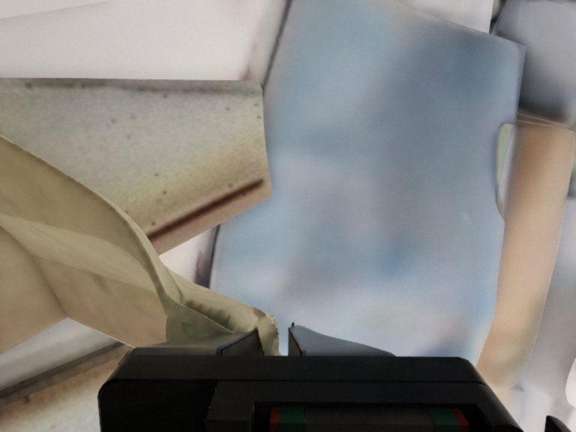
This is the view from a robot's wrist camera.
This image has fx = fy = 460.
[INFO] camera range to the spot at (377, 180): 0.339 m
[INFO] distance the spot at (184, 174) to the spot at (27, 163): 0.107 m
[INFO] closer to viewer the spot at (27, 163) vs the spot at (293, 310): The spot at (27, 163)
[INFO] estimated depth of the spot at (184, 174): 0.266 m
[INFO] the spot at (100, 307) observed depth: 0.222 m
